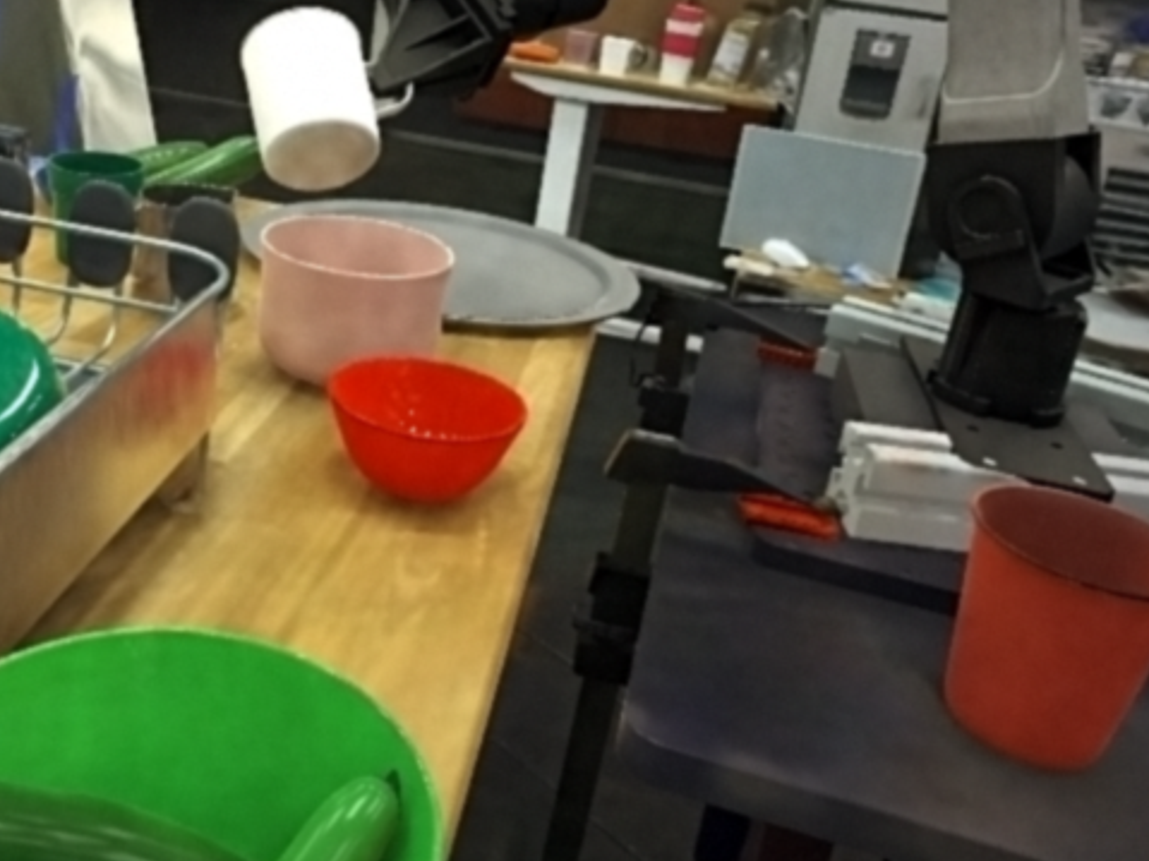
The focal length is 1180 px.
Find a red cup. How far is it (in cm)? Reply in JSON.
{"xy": [1066, 567], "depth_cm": 47.4}
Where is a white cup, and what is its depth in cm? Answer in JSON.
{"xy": [329, 125], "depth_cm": 64.5}
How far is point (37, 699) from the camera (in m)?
0.375
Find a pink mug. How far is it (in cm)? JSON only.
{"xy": [320, 296], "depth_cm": 72.6}
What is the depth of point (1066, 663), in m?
0.420
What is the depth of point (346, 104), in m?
0.651
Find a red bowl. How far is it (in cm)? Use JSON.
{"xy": [384, 418], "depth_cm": 69.0}
